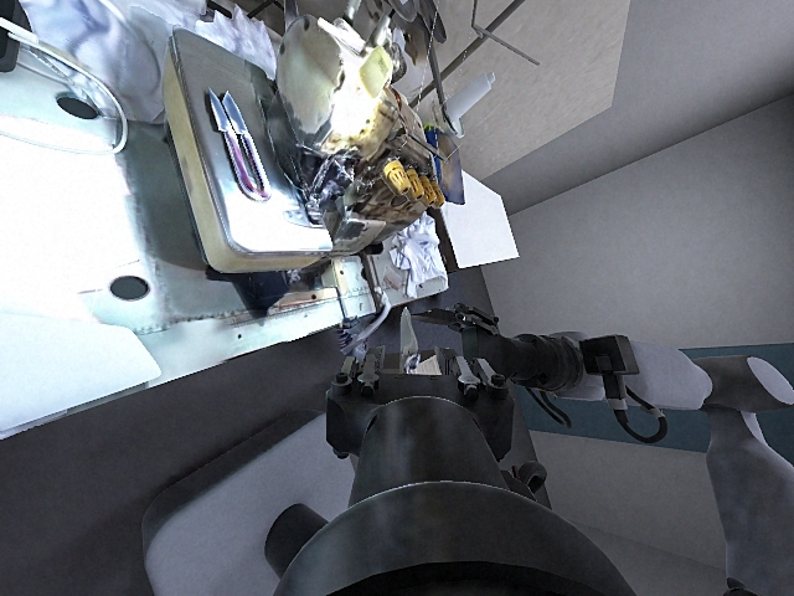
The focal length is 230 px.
Operator: What move in the plane normal to the approach direction makes the tool tip face pixel (76, 82) head-on (meters)? No need to be exact.
Robot: left: 0.32; up: 0.25
Operator: What move in the plane normal to the approach direction makes the tool tip face pixel (274, 62) head-on (meters)? No need to be exact.
Robot: left: 0.18; up: 0.37
Operator: What move in the plane normal to the approach direction makes the tool tip face pixel (524, 350) head-on (meters)? No need to be exact.
Robot: right: 0.13; down: 0.01
